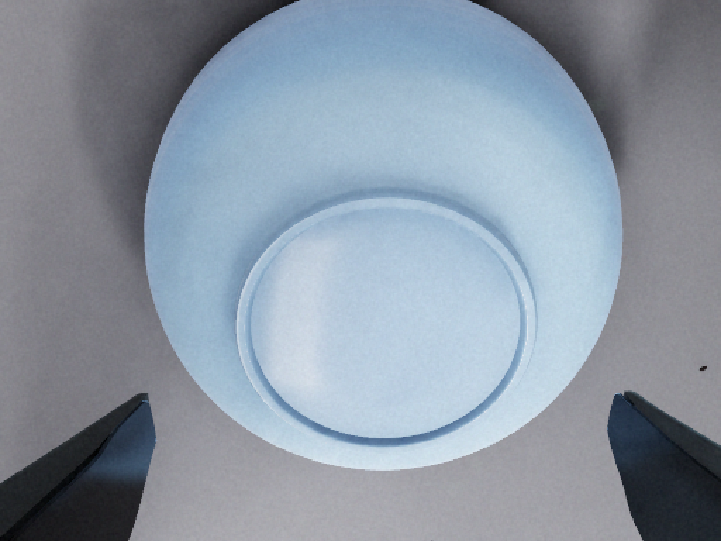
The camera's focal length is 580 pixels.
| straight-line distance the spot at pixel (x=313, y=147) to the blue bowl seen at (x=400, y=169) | 1.7 cm |
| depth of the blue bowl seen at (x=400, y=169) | 11.2 cm |
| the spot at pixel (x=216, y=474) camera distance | 21.9 cm |
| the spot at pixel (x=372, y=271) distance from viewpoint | 11.8 cm |
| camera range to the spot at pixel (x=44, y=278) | 18.3 cm |
